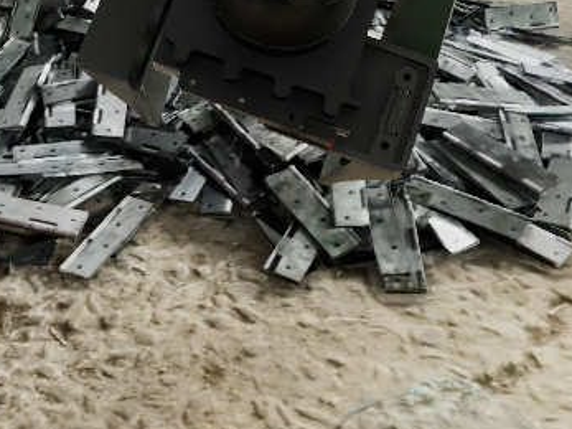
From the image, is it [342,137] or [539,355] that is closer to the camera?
[342,137]

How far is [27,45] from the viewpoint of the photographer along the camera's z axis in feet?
2.956

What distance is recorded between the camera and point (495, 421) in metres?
0.520

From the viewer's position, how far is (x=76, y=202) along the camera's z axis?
2.305 feet

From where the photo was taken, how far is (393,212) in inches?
27.18

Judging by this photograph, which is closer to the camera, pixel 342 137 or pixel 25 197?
pixel 342 137

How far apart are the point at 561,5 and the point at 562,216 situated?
0.857 m

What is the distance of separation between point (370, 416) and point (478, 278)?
0.201 meters

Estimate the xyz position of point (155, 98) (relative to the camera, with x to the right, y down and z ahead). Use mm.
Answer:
(-62, -55, 335)

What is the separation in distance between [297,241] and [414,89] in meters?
0.390

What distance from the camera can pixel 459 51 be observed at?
111.0cm

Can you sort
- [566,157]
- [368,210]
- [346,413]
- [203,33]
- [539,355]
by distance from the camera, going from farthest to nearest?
[566,157] → [368,210] → [539,355] → [346,413] → [203,33]

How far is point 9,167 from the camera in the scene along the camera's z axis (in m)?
0.726

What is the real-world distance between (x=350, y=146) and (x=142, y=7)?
10.2cm

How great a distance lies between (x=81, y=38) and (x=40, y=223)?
0.395 meters

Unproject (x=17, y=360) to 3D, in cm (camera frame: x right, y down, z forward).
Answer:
(-20.8, 11.3, 55.6)

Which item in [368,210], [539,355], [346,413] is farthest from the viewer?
[368,210]

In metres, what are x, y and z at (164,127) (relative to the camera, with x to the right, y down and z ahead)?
(-0.145, -0.103, 0.840)

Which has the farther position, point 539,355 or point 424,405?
point 539,355

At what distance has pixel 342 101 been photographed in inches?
10.51

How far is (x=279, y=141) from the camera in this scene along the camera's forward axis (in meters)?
0.746

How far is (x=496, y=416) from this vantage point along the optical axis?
0.524 meters

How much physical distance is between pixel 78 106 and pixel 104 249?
25.2 centimetres
